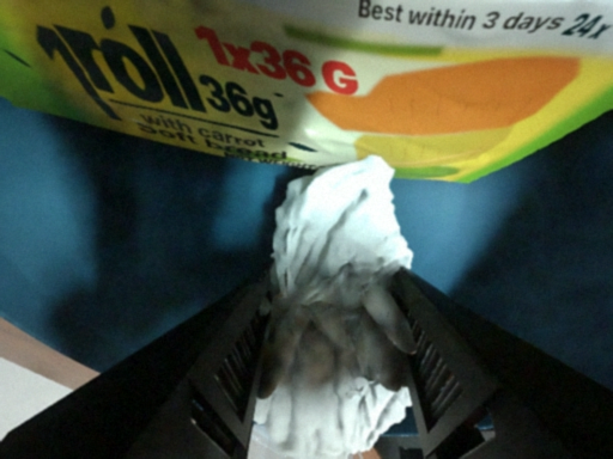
Prompt: Check whether the distance from the camera to pixel (135,185) exceeds 5 cm.
Response: yes

Prompt: How far does pixel (471,169) lie from the point of view of this shot?
Response: about 6.8 cm

Prompt: For pixel (360,257) and the white crumpled tissue @ (326,384), which is farther from the camera?
Response: the white crumpled tissue @ (326,384)

Prompt: Check if pixel (8,307) is closer to camera than pixel (156,233).
Response: yes

Prompt: Could you estimate how far pixel (602,238) is from the camera?
Response: about 6.5 cm

Prompt: What's the straight distance from pixel (360,257) over to pixel (135,185)?
Response: about 9.5 cm

